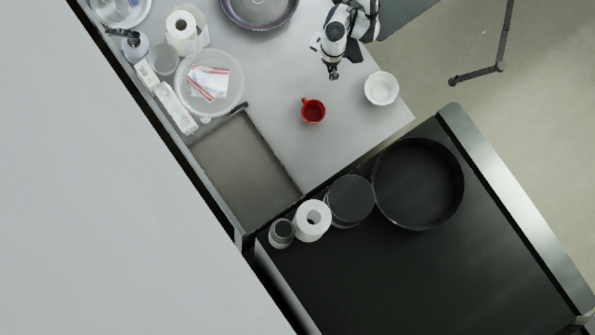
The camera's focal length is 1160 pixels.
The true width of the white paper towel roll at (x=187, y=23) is 0.15 m.
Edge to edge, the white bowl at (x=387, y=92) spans 0.13 m.
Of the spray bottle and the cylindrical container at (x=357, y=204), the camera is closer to the cylindrical container.
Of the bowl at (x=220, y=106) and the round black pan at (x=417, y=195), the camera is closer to the round black pan.
